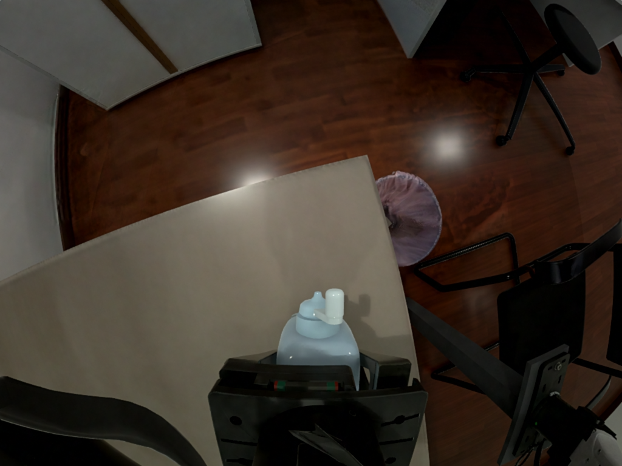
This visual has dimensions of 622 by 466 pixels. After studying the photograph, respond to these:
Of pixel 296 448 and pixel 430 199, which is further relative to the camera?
pixel 430 199

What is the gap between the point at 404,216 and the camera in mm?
920

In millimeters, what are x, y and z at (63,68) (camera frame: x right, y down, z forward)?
(-911, -607, 567)

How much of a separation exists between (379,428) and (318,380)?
0.038 meters

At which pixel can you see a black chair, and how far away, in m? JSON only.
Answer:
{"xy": [554, 303], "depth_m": 0.560}

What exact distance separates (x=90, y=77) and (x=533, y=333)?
1.772 metres

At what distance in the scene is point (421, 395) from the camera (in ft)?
0.331

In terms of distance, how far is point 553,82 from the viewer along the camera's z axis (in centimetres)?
100.0

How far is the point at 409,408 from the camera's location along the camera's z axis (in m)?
0.101

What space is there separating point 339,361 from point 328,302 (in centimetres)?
4.1

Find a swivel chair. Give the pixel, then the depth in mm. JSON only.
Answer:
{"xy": [531, 69], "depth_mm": 871}

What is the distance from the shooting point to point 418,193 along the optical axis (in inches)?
30.58

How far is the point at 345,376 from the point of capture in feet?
0.381

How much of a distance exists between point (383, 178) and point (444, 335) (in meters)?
0.455

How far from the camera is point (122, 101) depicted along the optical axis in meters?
0.957

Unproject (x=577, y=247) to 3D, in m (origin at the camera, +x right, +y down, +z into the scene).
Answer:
(0.860, 0.046, 0.575)

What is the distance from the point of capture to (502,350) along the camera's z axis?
1.909 ft

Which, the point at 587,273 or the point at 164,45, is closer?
the point at 164,45

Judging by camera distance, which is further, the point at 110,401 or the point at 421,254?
the point at 421,254
